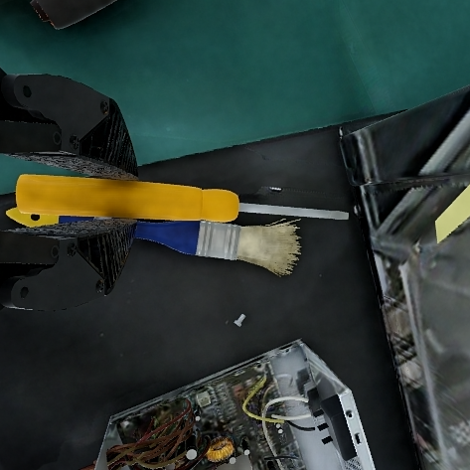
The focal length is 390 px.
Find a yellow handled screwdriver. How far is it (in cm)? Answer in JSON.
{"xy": [90, 195], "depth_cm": 18.2}
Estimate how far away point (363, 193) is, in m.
0.278
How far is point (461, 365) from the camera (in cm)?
22.2
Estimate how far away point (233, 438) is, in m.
0.273
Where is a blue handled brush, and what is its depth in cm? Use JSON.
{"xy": [275, 255], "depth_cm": 26.9}
